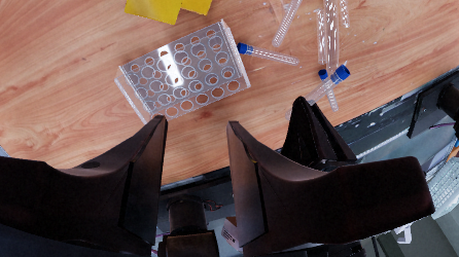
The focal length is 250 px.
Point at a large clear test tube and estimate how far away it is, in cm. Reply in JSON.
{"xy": [329, 13], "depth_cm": 26.5}
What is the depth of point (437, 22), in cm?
31.1
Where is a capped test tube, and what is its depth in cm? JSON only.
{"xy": [327, 84], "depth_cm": 21.4}
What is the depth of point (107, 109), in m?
0.31
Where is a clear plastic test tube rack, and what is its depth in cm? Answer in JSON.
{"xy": [125, 81], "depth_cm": 25.2}
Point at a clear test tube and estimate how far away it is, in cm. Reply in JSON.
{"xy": [250, 51], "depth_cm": 28.1}
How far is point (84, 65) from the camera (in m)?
0.27
